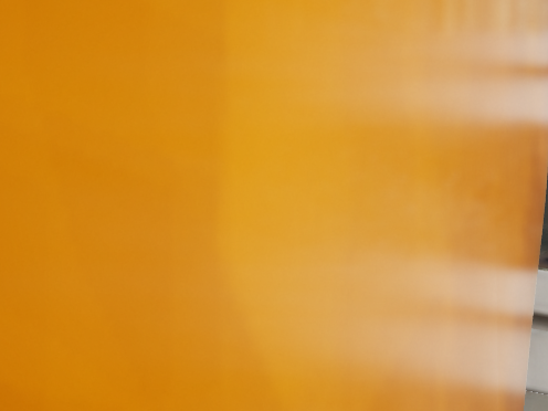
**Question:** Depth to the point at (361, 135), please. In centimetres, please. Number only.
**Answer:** 7.0

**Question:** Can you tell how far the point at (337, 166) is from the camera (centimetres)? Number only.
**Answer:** 6.5

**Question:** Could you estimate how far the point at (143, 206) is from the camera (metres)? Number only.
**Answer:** 0.038

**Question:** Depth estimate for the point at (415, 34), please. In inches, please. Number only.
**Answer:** 3.4

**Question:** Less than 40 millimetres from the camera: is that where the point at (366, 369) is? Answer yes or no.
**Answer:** no

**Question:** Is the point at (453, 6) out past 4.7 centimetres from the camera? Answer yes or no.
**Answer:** yes

